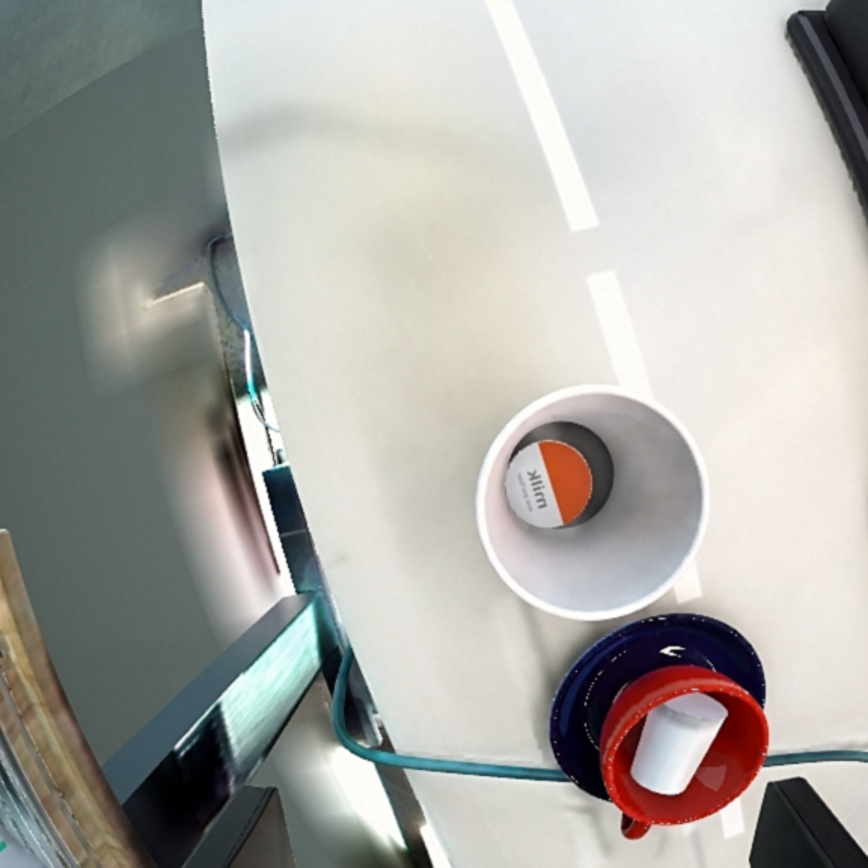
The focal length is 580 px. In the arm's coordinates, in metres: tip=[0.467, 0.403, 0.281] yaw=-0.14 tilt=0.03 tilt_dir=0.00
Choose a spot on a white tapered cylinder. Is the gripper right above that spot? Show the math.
White tapered cylinder: pixel (689, 737)
Spot straight below the gripper: (499, 543)
Offset right in the image ≈ 0.097 m
Offset up in the image ≈ -0.093 m
Image right, in the arm's axes = (cos(yaw), sin(yaw)) = (cos(-0.14), sin(-0.14)) = (0.990, -0.140)
Image up, in the arm's axes = (-sin(yaw), cos(yaw)) = (0.140, 0.990)
Move = offset right · image right + offset up · image up = 0.097 · (0.990, -0.140) + (-0.093) · (0.140, 0.990) = (0.083, -0.106) m
Target = tip + move = (0.467, 0.403) + (0.083, -0.106) = (0.550, 0.297) m
Length of the move = √(0.083² + (-0.106)²) = 0.135 m
Lined up (within 0.02 m)? 0.135 ≥ 0.02, so no
